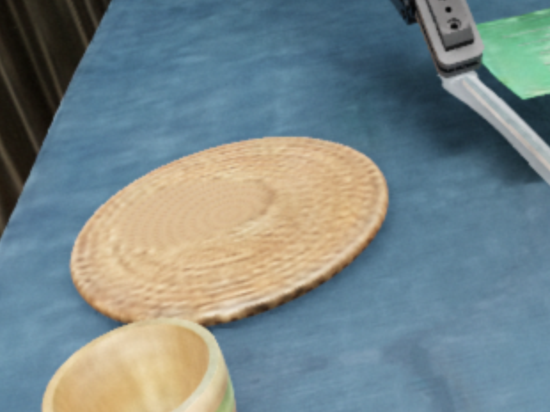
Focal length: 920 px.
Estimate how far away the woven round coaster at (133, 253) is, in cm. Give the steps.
True size ~ 15.3 cm
Edges: (74, 284), (384, 181)
Size in the image = sqrt((384 - 74)**2 + (284 - 181)**2) = 327 px
Distance from the camera = focal length * true size / size in the image = 920 * 15.3 / 327 = 43.0 cm
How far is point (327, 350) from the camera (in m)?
0.37
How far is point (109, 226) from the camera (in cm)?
46.2
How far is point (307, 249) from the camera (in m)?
0.42
